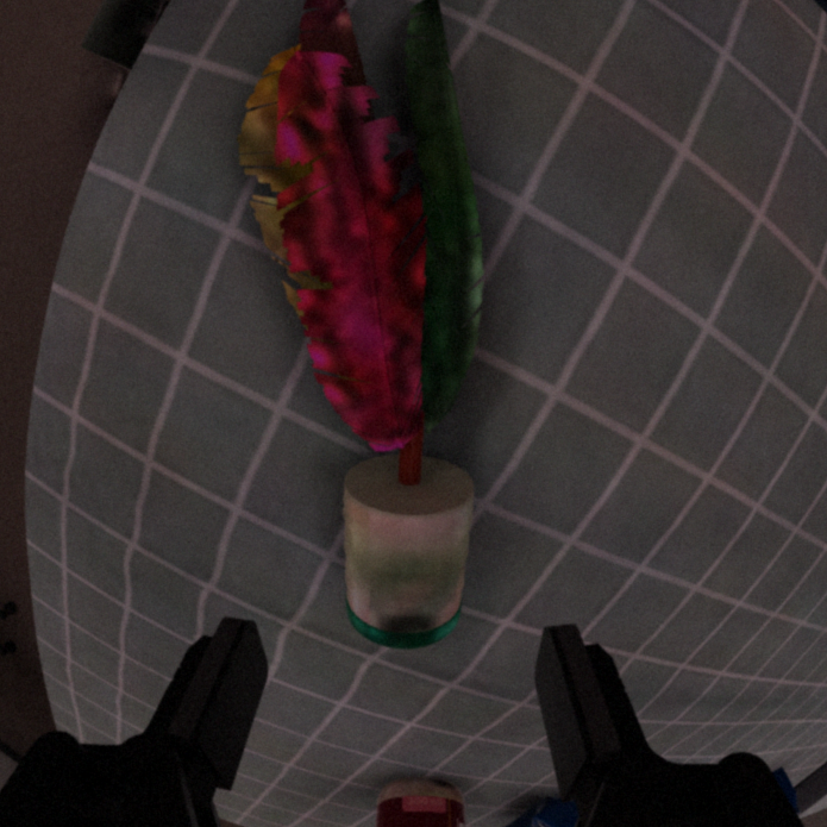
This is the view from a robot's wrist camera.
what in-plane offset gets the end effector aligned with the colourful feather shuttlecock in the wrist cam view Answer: 0.7 cm left; 7.6 cm up
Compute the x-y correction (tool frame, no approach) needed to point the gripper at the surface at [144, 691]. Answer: 16.1 cm left; 14.3 cm down
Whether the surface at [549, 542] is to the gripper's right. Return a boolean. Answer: true
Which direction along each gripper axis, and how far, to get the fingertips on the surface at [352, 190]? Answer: 0.9 cm left; 10.2 cm up; 2.6 cm forward
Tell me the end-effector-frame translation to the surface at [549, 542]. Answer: 5.3 cm right; 1.4 cm down; 6.6 cm forward
